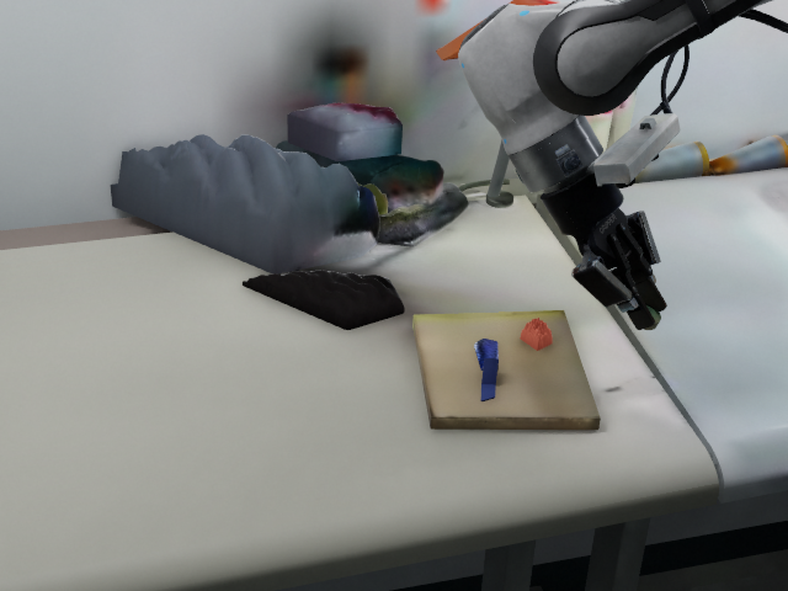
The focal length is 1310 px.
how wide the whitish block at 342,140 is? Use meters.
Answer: 0.08
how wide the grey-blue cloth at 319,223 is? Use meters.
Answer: 0.15
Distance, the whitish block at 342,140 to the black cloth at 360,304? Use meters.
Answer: 0.25
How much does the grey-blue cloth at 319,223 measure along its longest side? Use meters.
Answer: 0.35
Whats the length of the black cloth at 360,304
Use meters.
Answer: 0.17
